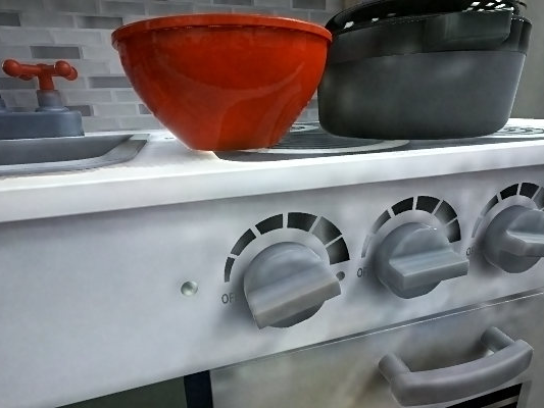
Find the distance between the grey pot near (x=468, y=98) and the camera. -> 16.0 centimeters from the camera.
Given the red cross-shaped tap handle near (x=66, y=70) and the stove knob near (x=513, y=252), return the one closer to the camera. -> I'd say the stove knob.
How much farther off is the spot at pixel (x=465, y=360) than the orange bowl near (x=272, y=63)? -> 9.0 centimeters, approximately.
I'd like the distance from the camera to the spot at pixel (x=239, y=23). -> The spot at pixel (x=239, y=23) sits about 11.8 centimeters away.
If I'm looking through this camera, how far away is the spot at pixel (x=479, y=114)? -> The spot at pixel (x=479, y=114) sits about 16.5 centimeters away.
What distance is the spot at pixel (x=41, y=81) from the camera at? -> Its depth is about 27.2 centimeters.
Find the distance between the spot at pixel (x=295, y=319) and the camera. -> The spot at pixel (x=295, y=319) sits about 14.9 centimeters away.
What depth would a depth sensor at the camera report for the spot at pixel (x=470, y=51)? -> About 15.3 centimeters from the camera.
